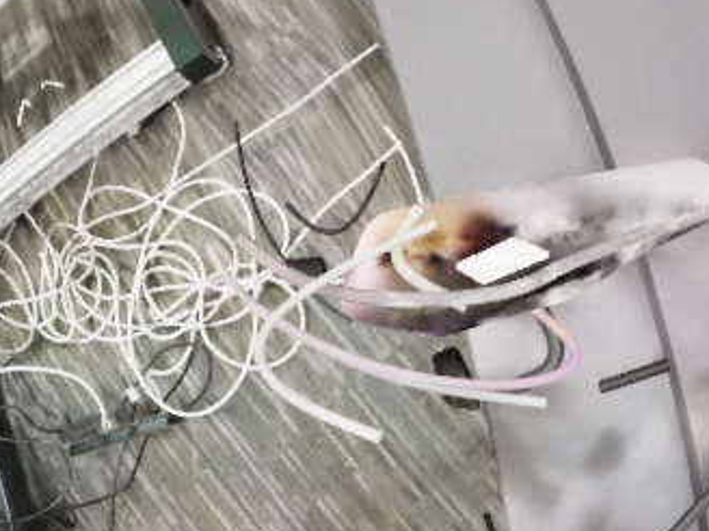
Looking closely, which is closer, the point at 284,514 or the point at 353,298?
the point at 353,298

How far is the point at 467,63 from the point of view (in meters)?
0.24

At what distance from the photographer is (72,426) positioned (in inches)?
47.25

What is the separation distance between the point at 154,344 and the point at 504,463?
1065mm

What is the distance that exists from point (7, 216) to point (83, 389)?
1.280 feet

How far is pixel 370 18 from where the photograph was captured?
1.18 m

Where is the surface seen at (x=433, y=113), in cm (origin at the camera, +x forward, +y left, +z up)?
(24.3, -3.1, 6.0)

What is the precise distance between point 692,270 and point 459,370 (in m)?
0.10

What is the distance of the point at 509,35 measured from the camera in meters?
0.24

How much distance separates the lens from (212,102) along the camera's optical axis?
1.23 meters

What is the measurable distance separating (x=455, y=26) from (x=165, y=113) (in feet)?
3.68

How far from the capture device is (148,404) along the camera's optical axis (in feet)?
3.83

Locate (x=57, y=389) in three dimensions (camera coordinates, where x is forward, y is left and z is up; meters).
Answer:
(1.221, 0.629, -0.263)

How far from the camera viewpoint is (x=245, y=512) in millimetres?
1094

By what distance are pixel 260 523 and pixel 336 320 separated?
402 mm

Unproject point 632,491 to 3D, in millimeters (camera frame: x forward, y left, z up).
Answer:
(207, -103, -82)

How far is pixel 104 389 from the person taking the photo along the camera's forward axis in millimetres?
1194

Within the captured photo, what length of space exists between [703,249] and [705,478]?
7.9 cm

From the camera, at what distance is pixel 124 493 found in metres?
1.15
